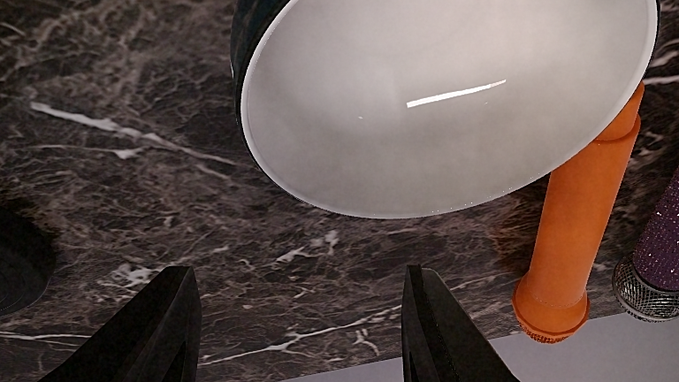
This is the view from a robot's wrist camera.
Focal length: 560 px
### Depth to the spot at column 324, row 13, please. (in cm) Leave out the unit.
18.4

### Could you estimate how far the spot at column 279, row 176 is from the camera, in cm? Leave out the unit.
16.7

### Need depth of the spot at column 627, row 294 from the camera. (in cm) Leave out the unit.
37.4

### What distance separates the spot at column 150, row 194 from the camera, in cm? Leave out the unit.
26.6

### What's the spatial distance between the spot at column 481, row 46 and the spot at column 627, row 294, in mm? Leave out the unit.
256

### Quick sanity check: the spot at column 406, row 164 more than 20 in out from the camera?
no

